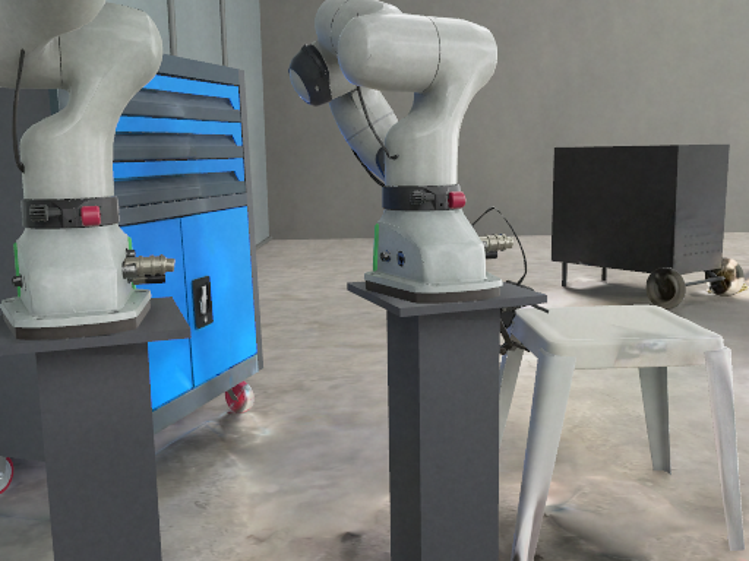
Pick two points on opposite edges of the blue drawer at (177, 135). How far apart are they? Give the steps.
True size ≈ 9.5 cm
Opposite edges: (177, 119), (177, 159)
Size in pixels = 159 − 119 = 40 px
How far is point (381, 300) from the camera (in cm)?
110.1
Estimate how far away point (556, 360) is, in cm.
140.9
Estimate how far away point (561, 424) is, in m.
1.412
